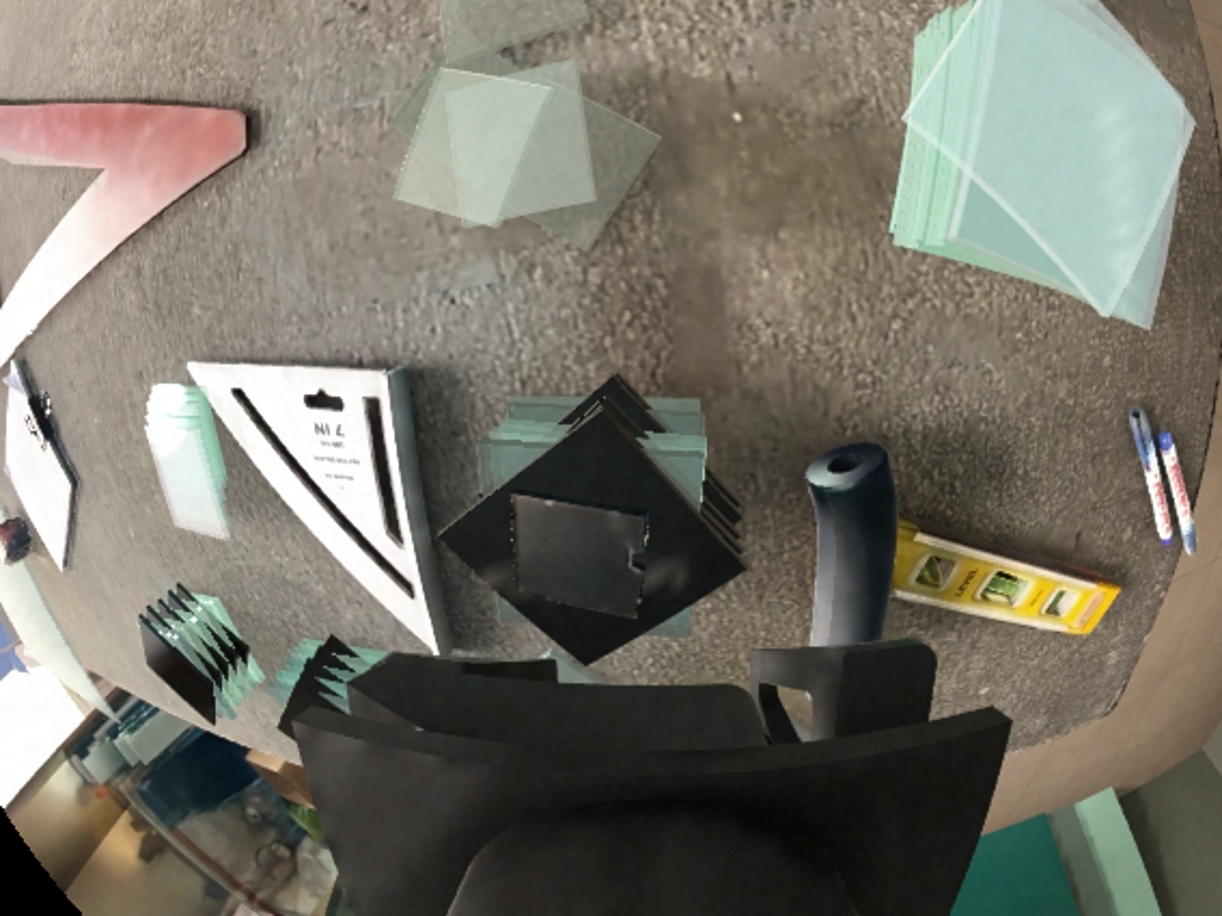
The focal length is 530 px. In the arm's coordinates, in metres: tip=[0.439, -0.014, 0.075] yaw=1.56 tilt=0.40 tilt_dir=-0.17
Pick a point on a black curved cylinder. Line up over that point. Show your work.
Black curved cylinder: at (863, 539)
Going straight down, the gripper lands at: (664, 568)
Offset right in the image ≈ 0.085 m
Offset up in the image ≈ 0.008 m
Image right, in the arm's axes = (cos(yaw), sin(yaw)) = (cos(1.56), sin(1.56)) = (0.011, 1.000)
Image up, in the arm's axes = (-sin(yaw), cos(yaw)) = (-1.000, 0.011)
Move = offset right × image right + offset up × image up = 0.085 × (0.011, 1.000) + 0.008 × (-1.000, 0.011) = (-0.007, 0.085) m
New position = tip + move = (0.439, -0.014) + (-0.007, 0.085) = (0.432, 0.071) m
Length of the move = √((-0.007)² + 0.085²) = 0.085 m
Lined up already (within 0.02 m)? 0.085 ≥ 0.02, so no
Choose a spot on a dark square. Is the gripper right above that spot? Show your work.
Dark square: at (567, 470)
Going straight down, the gripper lands at: (664, 568)
Offset right in the image ≈ -0.036 m
Offset up in the image ≈ 0.043 m
Image right, in the arm's axes = (cos(yaw), sin(yaw)) = (cos(1.56), sin(1.56)) = (0.011, 1.000)
Image up, in the arm's axes = (-sin(yaw), cos(yaw)) = (-1.000, 0.011)
Move = offset right × image right + offset up × image up = -0.036 × (0.011, 1.000) + 0.043 × (-1.000, 0.011) = (-0.043, -0.036) m
New position = tip + move = (0.439, -0.014) + (-0.043, -0.036) = (0.396, -0.050) m
Length of the move = √((-0.043)² + (-0.036)²) = 0.056 m
Lined up (within 0.02 m)? 0.056 ≥ 0.02, so no
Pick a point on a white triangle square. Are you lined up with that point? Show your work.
White triangle square: at (348, 440)
Going straight down, the gripper lands at: (664, 568)
Offset right in the image ≈ -0.177 m
Offset up in the image ≈ 0.030 m
Image right, in the arm's axes = (cos(yaw), sin(yaw)) = (cos(1.56), sin(1.56)) = (0.011, 1.000)
Image up, in the arm's axes = (-sin(yaw), cos(yaw)) = (-1.000, 0.011)
Move = offset right × image right + offset up × image up = -0.177 × (0.011, 1.000) + 0.030 × (-1.000, 0.011) = (-0.032, -0.177) m
New position = tip + move = (0.439, -0.014) + (-0.032, -0.177) = (0.407, -0.191) m
Length of the move = √((-0.032)² + (-0.177)²) = 0.180 m
Lined up (within 0.02 m)? 0.180 ≥ 0.02, so no
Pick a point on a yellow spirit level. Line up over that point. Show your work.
Yellow spirit level: at (994, 598)
Going straight down, the gripper lands at: (664, 568)
Offset right in the image ≈ 0.202 m
Offset up in the image ≈ -0.067 m
Image right, in the arm's axes = (cos(yaw), sin(yaw)) = (cos(1.56), sin(1.56)) = (0.011, 1.000)
Image up, in the arm's axes = (-sin(yaw), cos(yaw)) = (-1.000, 0.011)
Move = offset right × image right + offset up × image up = 0.202 × (0.011, 1.000) + (-0.067) × (-1.000, 0.011) = (0.069, 0.201) m
New position = tip + move = (0.439, -0.014) + (0.069, 0.201) = (0.508, 0.187) m
Length of the move = √(0.069² + 0.201²) = 0.213 m
Lined up already (within 0.02 m)? 0.213 ≥ 0.02, so no
